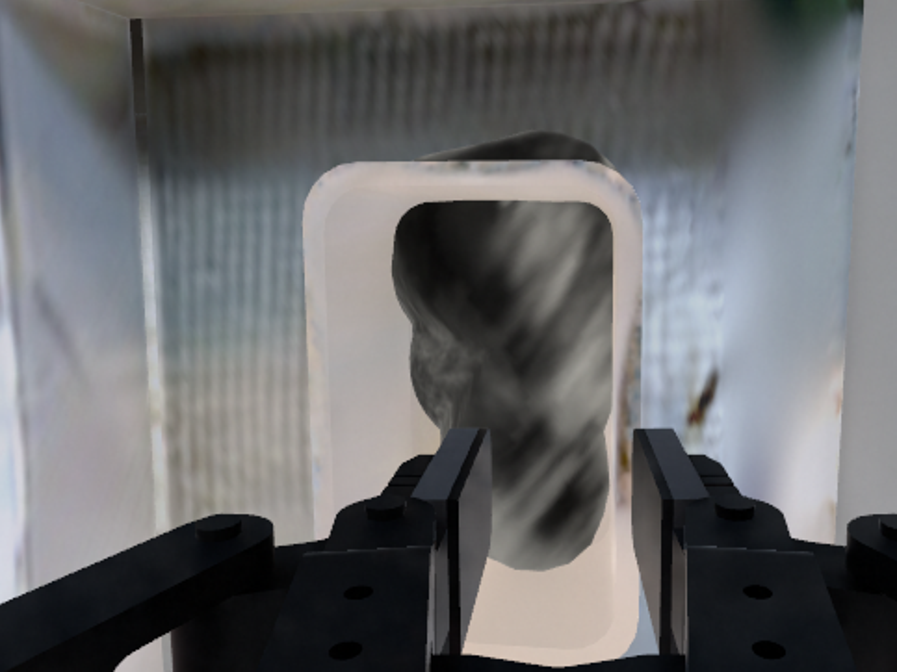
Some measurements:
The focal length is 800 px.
> i need the depth for the spot at pixel (218, 489)
(Unit: inches) Reply in plain English.
Measured from the camera, the spot at pixel (218, 489) is 11.2 in away.
> Tell me how to nudge the arm so it's aiming right at the spot at pixel (370, 12). (Unit: inches) Reply in plain English.
Pointing the fingers straight at the spot at pixel (370, 12) calls for a shift of 2.4 in left and 4.3 in up.
> Sideways adjustment for the spot at pixel (90, 190), in inches? Reply in plain English.
The arm's lateral step to align the jaws with the spot at pixel (90, 190) is 5.8 in left.
> You're trying to reach the spot at pixel (218, 489). Move left or right? Reply in plain English.
To grasp the spot at pixel (218, 489), the jaws have to slide left.
> In the wrist cam, what up/down offset separates the end effector's pointing axis from the spot at pixel (90, 190), in inches? Reply in plain English.
In the wrist view, the vertical jog that puts the tool tip in line with the spot at pixel (90, 190) is 2.1 in up.
